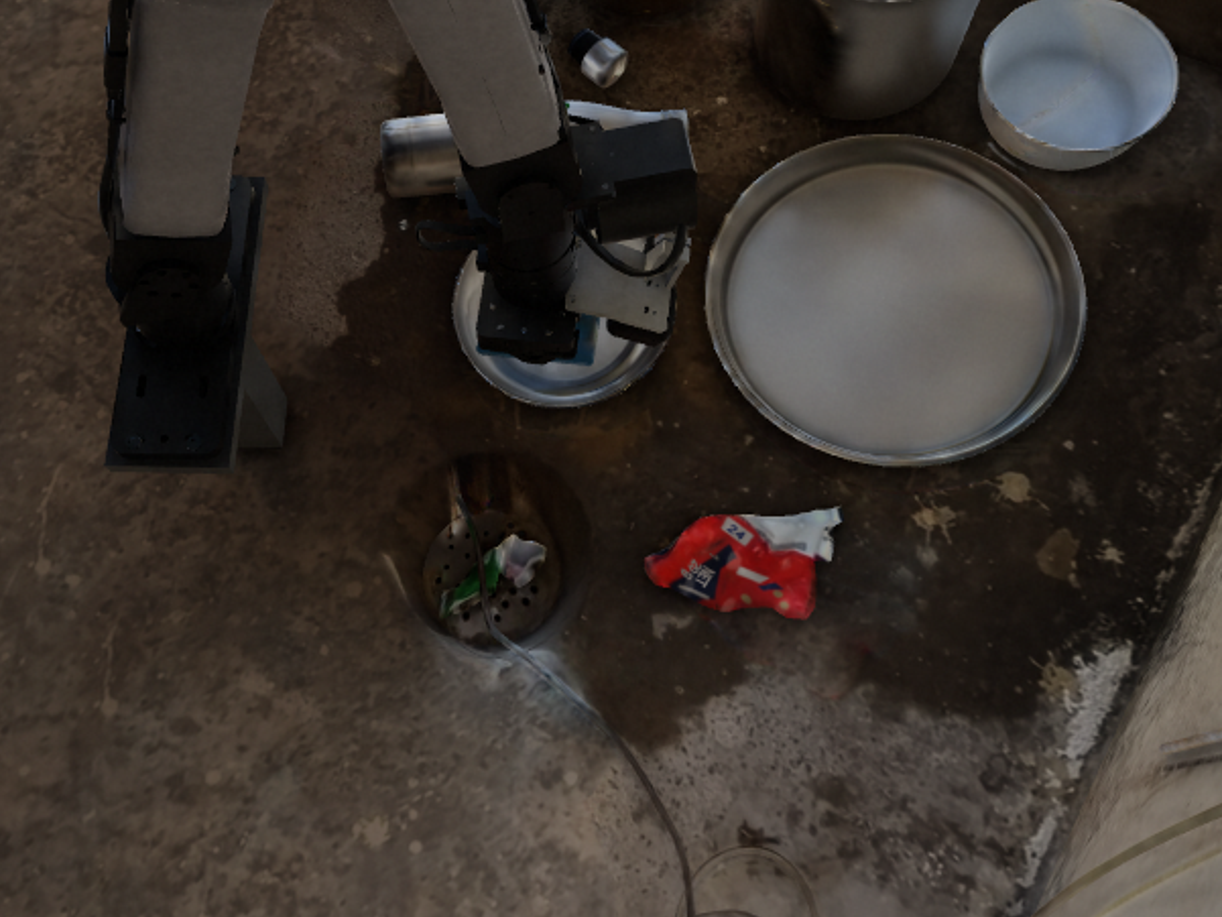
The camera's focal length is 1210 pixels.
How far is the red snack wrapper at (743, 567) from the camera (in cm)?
89.1
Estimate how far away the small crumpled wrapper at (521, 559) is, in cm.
99.5
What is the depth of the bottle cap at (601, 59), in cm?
102.8
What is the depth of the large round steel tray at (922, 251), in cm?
89.6
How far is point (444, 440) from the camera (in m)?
0.970
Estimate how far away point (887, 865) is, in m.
0.812
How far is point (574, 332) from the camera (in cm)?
79.3
